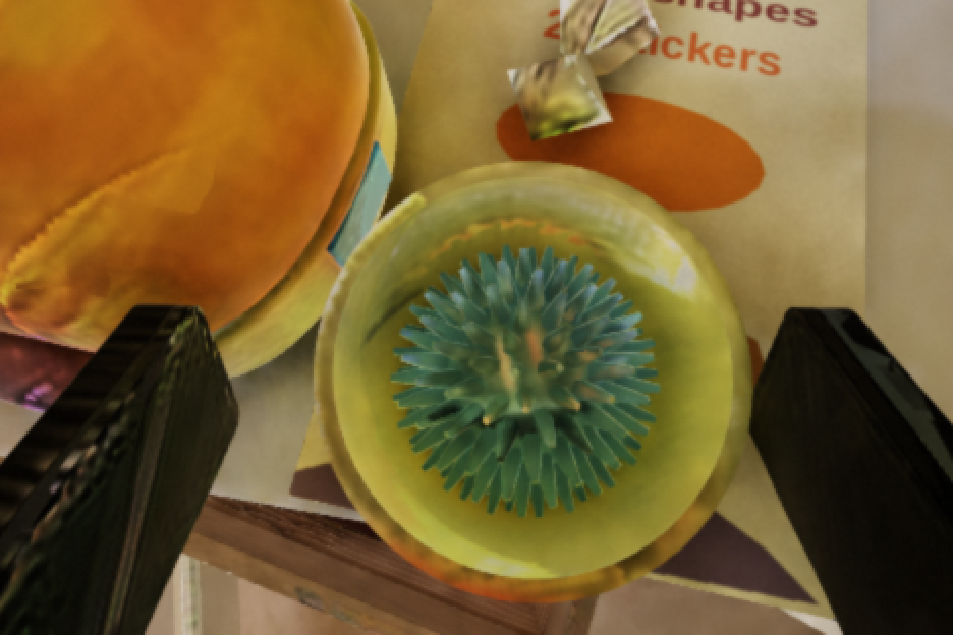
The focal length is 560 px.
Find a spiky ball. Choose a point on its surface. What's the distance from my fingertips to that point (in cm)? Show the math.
Where the fingertips would meet: pixel (492, 320), depth ~ 7.9 cm
Spiky ball: pixel (538, 418), depth ~ 8.3 cm
Forward = object depth - fingertip depth = 8.3 - 7.9 = 0.4 cm
Right of the fingertips ~ 0.7 cm
Down from the fingertips ~ 1.5 cm
Total distance = sqrt(forward**2 + right**2 + down**2) = sqrt(0.4**2 + 0.7**2 + 1.5**2) = 1.7 cm
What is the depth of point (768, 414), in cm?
7.1
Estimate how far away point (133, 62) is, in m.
0.069
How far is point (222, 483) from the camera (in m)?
0.105
